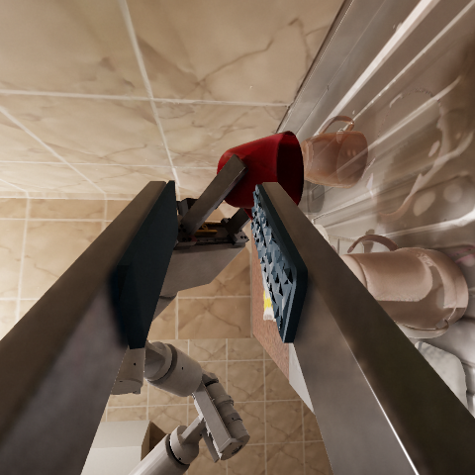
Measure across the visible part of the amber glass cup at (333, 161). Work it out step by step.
Actual size ≈ 10.3 cm
Endpoints: (333, 116), (333, 187)
Size in pixels = 187 - 116 = 71 px
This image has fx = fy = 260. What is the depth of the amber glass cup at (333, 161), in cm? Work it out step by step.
Distance = focal length * actual size / size in pixels = 260 * 10.3 / 71 = 37.7 cm
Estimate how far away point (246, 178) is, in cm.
23.7
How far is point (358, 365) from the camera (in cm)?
2.8
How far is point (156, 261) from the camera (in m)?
0.063
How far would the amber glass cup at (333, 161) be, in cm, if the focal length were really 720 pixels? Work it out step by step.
Distance = focal length * actual size / size in pixels = 720 * 10.3 / 71 = 104.5 cm
